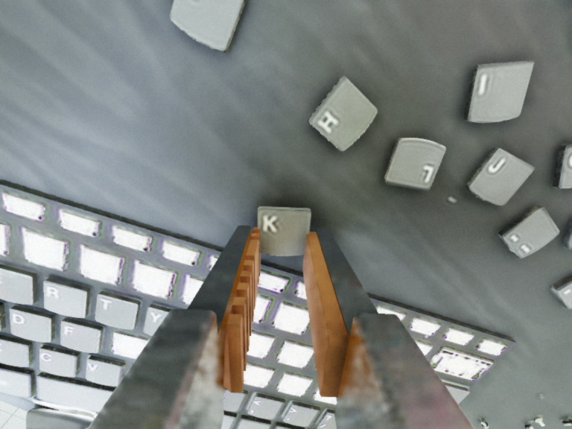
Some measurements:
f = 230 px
Question: From the camera's point of view, is the spot at (447, 383) or the spot at (219, 262) farther away?
Answer: I think the spot at (447, 383).

Question: How far away from the viewer does the grey semicolon keycap located at (532, 226) sit in mm?
Answer: It's roughly 82 mm from the lens.

Question: I need the actual distance from the spot at (126, 276) to the spot at (133, 253), not the on-screen one. Give it in mm.
Answer: ~11 mm

Question: how far away is the spot at (290, 346) from the spot at (219, 262)
Give it in mm.
Answer: My estimate is 70 mm.

Question: How long would a straight line from the spot at (497, 115) to the grey semicolon keycap located at (532, 226) be in mm?
Answer: Estimated: 43 mm.

